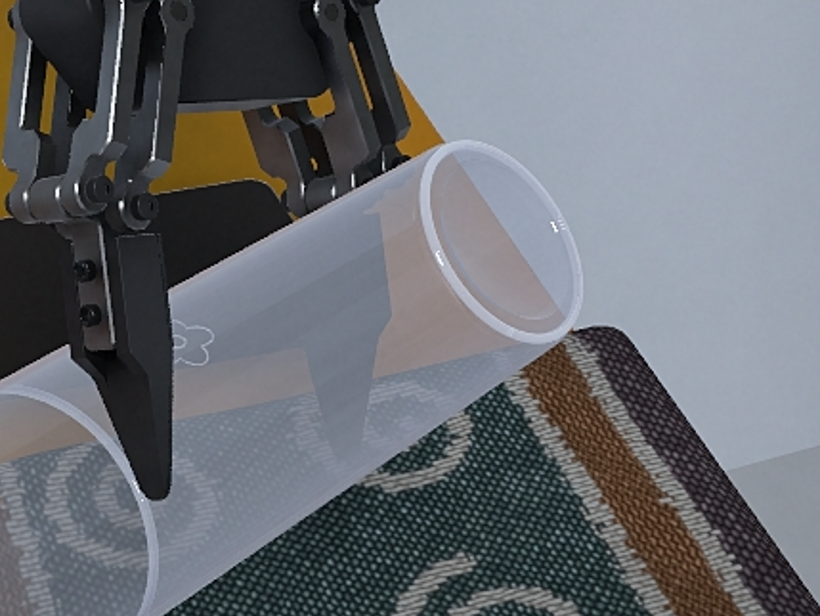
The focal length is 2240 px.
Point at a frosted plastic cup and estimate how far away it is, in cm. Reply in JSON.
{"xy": [274, 440], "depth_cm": 49.5}
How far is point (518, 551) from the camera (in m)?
0.638
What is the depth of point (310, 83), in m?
0.543
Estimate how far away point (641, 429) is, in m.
0.678
